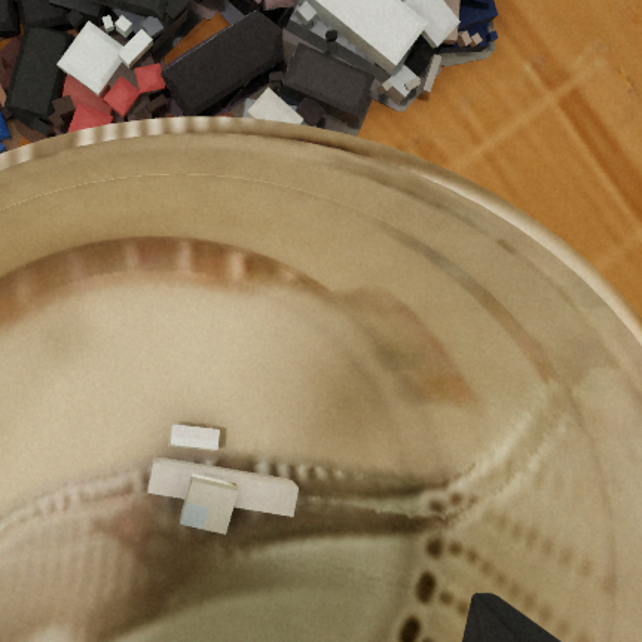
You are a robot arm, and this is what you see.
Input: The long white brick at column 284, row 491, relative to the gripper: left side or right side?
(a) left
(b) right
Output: b
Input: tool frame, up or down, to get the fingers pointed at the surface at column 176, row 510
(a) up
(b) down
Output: b
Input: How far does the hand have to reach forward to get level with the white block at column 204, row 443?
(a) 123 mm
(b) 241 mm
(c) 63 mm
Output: a
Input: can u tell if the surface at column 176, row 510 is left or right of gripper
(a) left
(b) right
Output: a
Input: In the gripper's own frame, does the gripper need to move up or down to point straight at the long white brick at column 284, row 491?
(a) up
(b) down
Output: b
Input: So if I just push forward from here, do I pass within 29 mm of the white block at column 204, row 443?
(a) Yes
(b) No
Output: b
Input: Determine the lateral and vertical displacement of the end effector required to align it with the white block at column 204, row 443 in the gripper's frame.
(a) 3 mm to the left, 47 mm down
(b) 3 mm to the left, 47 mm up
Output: a
